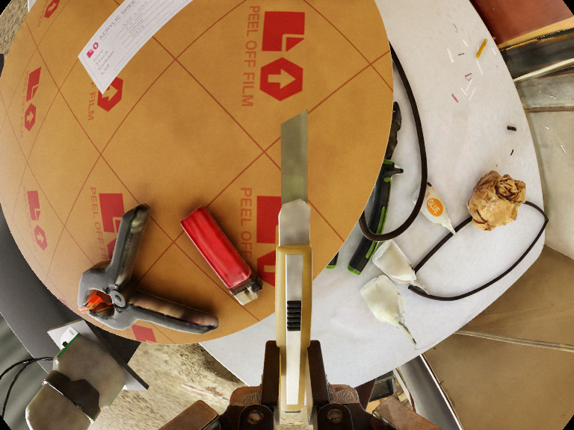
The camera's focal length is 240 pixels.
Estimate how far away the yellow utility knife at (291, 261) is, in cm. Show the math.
Real span ≈ 1.3 cm
Endpoints: (275, 261), (312, 261)
Span in pixels = 312 − 275 = 37 px
Distance = focal length × real span / span in pixels = 240 × 1.3 / 37 = 8.4 cm
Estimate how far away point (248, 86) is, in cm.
14.1
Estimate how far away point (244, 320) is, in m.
0.189
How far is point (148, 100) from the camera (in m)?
0.141
